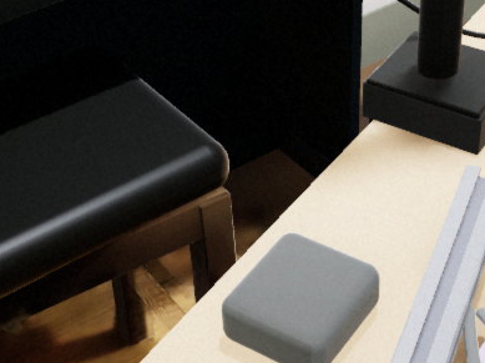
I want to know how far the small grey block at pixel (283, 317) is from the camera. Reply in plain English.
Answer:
Looks like 56.5 centimeters.
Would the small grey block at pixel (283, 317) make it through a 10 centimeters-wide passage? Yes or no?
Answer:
Yes
